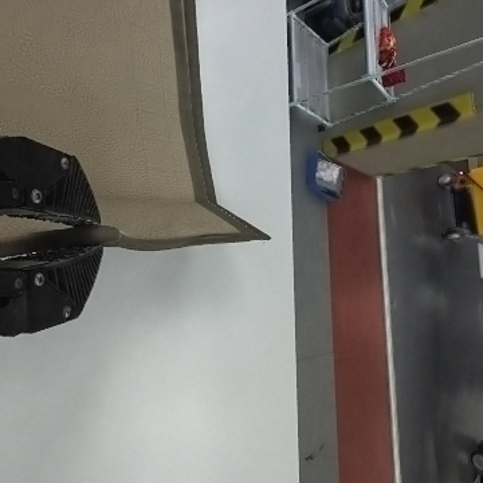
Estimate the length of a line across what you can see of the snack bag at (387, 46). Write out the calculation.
Real size ≈ 19.5 cm
Edge pixels: (387, 28), (387, 66)
Apparent size = 66 - 28 = 38 px
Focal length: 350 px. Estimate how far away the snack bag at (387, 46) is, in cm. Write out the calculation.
Distance = focal length * real size / apparent size = 350 * 19.5 / 38 = 179.6 cm
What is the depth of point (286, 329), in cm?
47.9
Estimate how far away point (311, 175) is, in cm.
203.0
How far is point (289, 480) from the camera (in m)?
0.454
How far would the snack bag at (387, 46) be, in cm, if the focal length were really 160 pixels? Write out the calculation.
Distance = focal length * real size / apparent size = 160 * 19.5 / 38 = 82.1 cm
